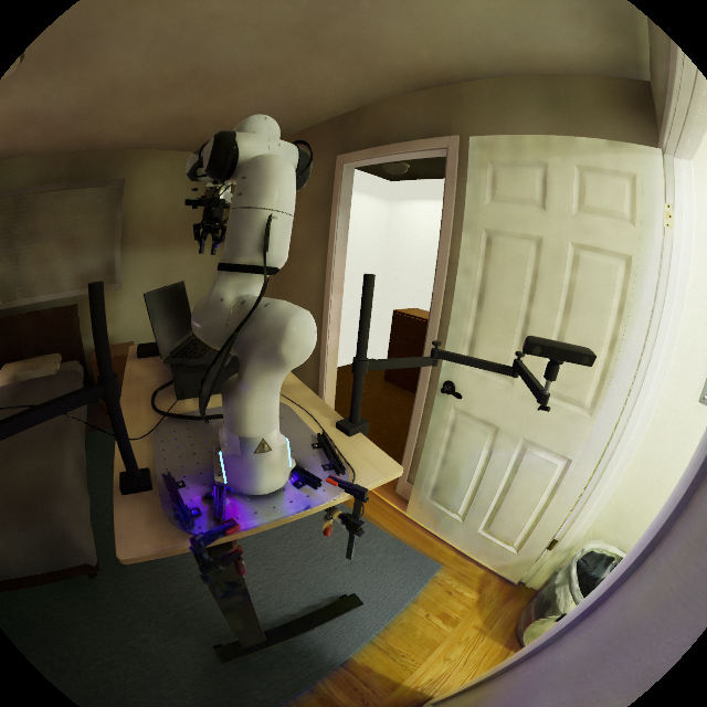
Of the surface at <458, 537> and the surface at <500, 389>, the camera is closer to the surface at <500, 389>.
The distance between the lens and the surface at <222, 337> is 47 centimetres.
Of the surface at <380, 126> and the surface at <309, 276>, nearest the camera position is the surface at <380, 126>.
